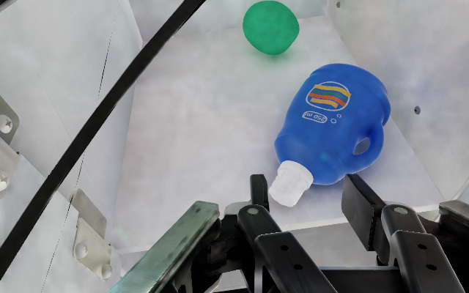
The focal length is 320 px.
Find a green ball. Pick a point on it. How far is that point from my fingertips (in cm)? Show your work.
Where the fingertips would meet: at (302, 188), depth ~ 16.9 cm
Green ball: at (267, 23), depth ~ 30.8 cm
Ahead = object depth - fingertip depth = 30.8 - 16.9 = 13.9 cm
Right of the fingertips ~ -0.4 cm
Down from the fingertips ~ -14.2 cm
Distance = sqrt(ahead**2 + right**2 + down**2) = sqrt(13.9**2 + (-0.4)**2 + (-14.2)**2) = 19.9 cm
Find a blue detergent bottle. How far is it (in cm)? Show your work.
Pixel: (349, 94)
Edges: (284, 120), (376, 159)
Span in the image = sqrt((376 - 284)**2 + (159 - 120)**2) = 100 px
Physical span ~ 7.0 cm
Depth = focal length * physical span / span in the image = 320 * 7.0 / 100 = 22.4 cm
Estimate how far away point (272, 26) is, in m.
0.307
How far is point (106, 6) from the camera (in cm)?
28.8
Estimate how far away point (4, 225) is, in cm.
12.0
